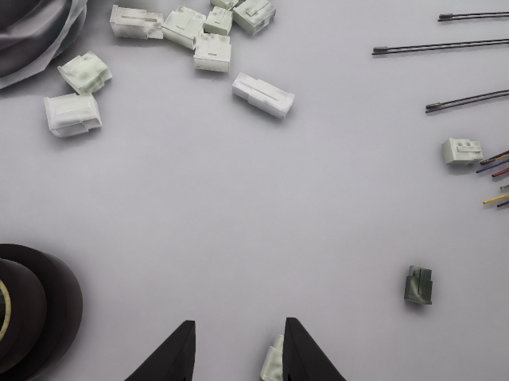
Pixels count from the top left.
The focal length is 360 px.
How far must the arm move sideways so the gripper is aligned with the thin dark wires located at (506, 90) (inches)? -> right 6.5
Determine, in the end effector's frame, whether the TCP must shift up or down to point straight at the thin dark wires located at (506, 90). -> up
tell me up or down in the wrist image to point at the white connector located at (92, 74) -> up
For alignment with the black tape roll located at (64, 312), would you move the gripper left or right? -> left
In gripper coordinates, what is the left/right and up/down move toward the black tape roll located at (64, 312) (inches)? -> left 3.1, down 1.1
